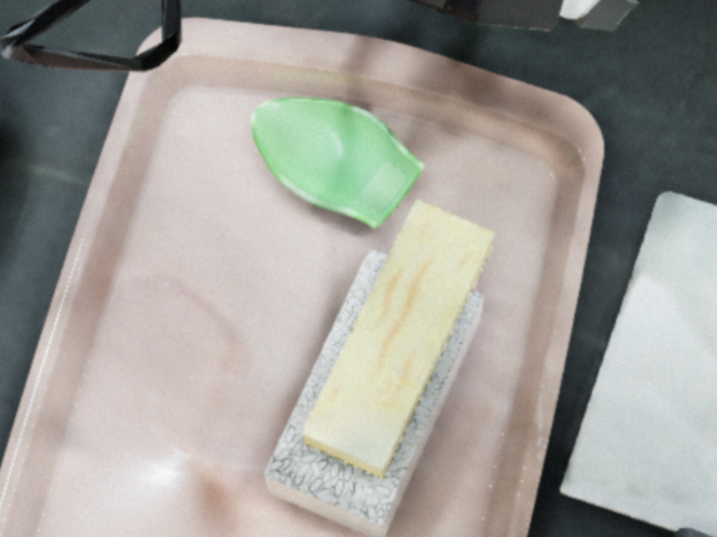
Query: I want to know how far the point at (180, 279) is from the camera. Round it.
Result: The point at (180, 279) sits about 57 centimetres away.
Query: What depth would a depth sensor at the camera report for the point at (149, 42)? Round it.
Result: Somewhere near 58 centimetres.
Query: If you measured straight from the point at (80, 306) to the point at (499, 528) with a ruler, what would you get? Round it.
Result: Straight line: 14 centimetres.
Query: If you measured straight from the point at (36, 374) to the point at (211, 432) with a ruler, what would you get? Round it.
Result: Close to 5 centimetres.
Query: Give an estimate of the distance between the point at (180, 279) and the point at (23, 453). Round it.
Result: About 7 centimetres.
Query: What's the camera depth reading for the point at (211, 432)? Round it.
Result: It's about 55 centimetres away.
